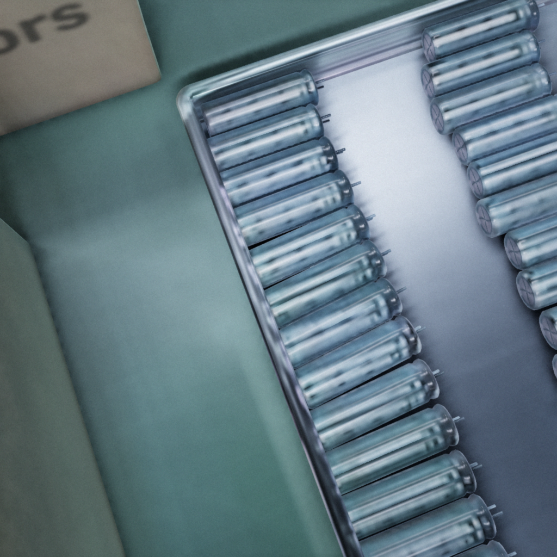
**Question:** Tell me the distance from the camera to the spot at (268, 314). Answer in a sentence.
**Answer:** Looking through the camera, the spot at (268, 314) is about 234 millimetres away.

**Question:** Tell me the distance from the camera to the capacitor at (356, 371). Answer in a sentence.
**Answer:** Looking through the camera, the capacitor at (356, 371) is about 231 millimetres away.

**Question:** Tell me the distance from the camera to the spot at (402, 153). Answer in a sentence.
**Answer:** Looking through the camera, the spot at (402, 153) is about 268 millimetres away.

**Question:** Tell me the distance from the camera to the spot at (484, 293). Answer in a sentence.
**Answer:** Looking through the camera, the spot at (484, 293) is about 252 millimetres away.

**Question:** Tell me the distance from the camera to the spot at (198, 10). Answer in a sentence.
**Answer:** Looking through the camera, the spot at (198, 10) is about 290 millimetres away.

**Question:** Tell me the distance from the camera to the spot at (424, 377). Answer in a sentence.
**Answer:** Looking through the camera, the spot at (424, 377) is about 230 millimetres away.

**Question:** depth check: the spot at (154, 117) vs the spot at (84, 7), which is farther
Answer in a sentence.
**Answer:** In terms of distance to the camera, between the spot at (154, 117) and the spot at (84, 7) the larger belongs to the spot at (154, 117).

